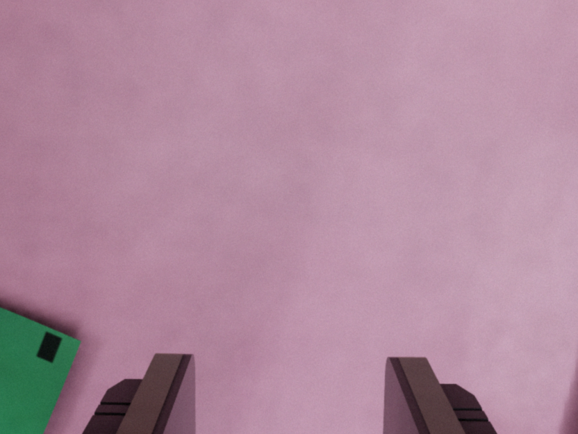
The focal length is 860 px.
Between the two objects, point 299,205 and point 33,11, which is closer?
point 33,11

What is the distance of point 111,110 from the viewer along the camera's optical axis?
22.4cm

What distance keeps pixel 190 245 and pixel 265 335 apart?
0.116 feet

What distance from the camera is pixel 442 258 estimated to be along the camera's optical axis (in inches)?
9.78

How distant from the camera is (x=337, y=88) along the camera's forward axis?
0.229 metres

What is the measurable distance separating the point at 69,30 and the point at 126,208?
5.0cm

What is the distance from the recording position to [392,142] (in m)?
0.235

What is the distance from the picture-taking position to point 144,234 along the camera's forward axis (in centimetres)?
23.7

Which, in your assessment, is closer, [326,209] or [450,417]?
[450,417]

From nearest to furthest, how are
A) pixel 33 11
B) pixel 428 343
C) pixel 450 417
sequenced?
pixel 450 417 < pixel 33 11 < pixel 428 343

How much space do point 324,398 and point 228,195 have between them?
0.071 metres

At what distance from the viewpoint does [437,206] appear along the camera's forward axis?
0.797ft

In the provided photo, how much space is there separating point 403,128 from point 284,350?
74 mm

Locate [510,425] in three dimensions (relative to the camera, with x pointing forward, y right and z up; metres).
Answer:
(0.270, 0.069, -0.065)

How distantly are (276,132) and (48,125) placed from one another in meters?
0.060

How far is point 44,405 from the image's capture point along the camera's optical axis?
245mm

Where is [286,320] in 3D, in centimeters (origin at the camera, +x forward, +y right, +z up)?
(25.0, -0.1, -3.0)

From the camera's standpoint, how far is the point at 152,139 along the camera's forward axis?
22.8 cm

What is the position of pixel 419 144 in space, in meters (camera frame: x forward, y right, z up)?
(0.236, 0.036, 0.020)

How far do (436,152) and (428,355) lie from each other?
6.3 cm

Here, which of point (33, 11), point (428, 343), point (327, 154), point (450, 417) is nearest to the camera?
point (450, 417)

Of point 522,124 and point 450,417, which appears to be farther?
point 522,124

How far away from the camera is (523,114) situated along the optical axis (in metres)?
0.237
